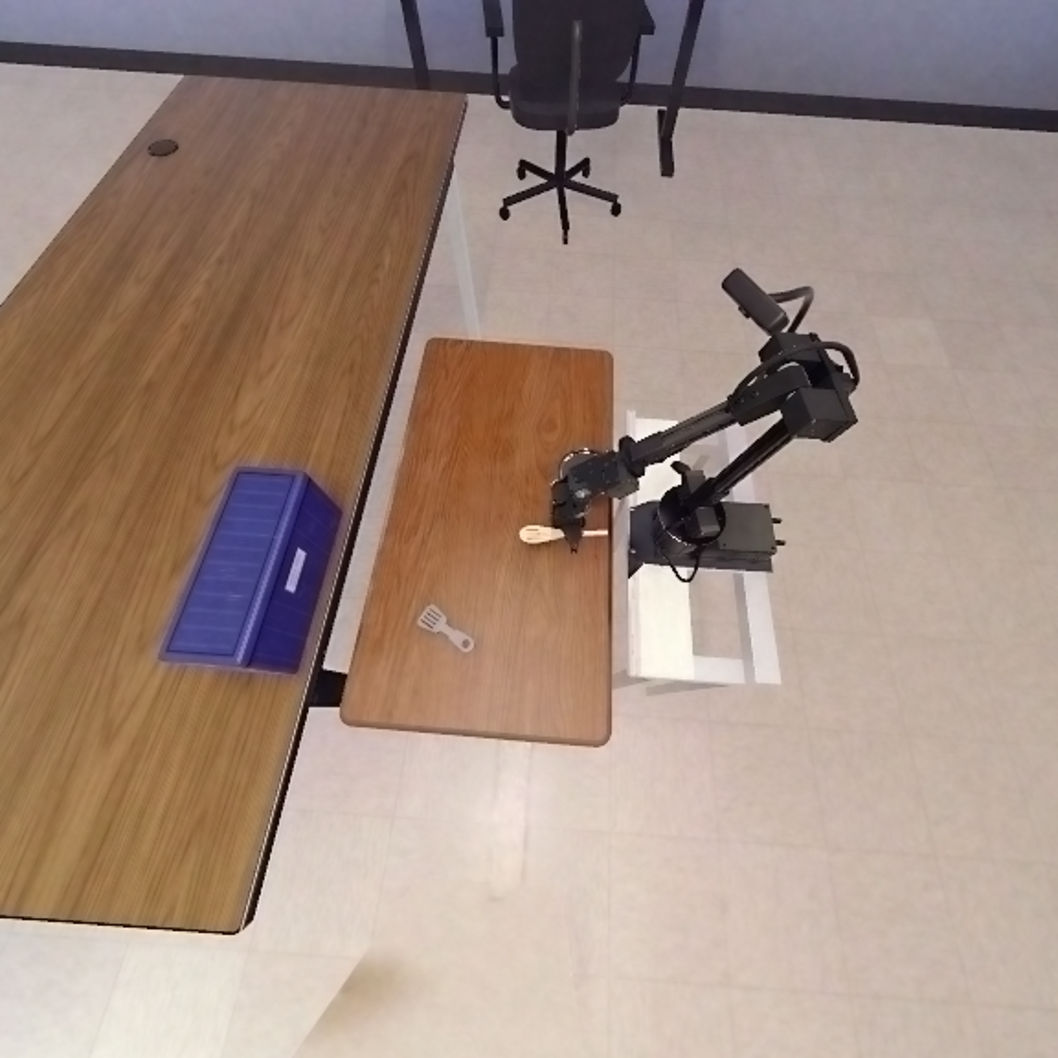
(1) From the camera, how far is the blue bin at (239,601), in centimeters?
Solution: It's about 46.1 cm away.
(2) So how long's the blue bin at (239,601), in centimeters?
Solution: It measures roughly 23.6 cm.
